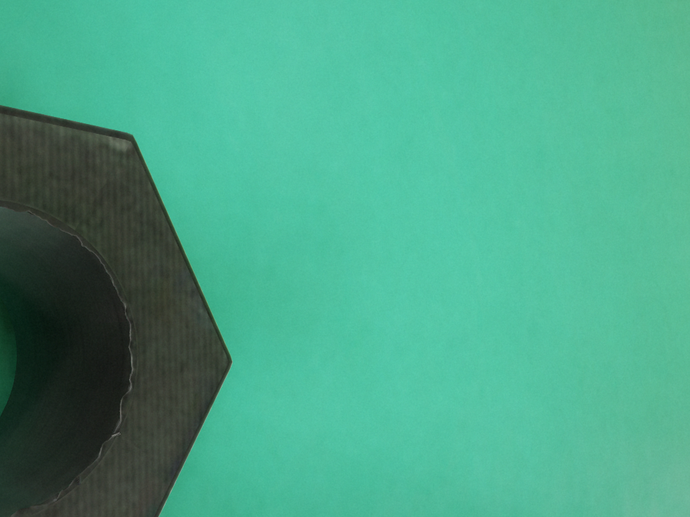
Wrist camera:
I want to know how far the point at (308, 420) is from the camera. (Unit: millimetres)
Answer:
276 mm
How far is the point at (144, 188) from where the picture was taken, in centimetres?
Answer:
15.9 cm
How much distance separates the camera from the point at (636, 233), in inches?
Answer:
17.9 in
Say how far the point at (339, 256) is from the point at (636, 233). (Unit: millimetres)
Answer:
227 mm
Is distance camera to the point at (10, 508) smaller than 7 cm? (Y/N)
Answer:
N
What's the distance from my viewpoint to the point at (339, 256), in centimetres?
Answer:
29.3 cm
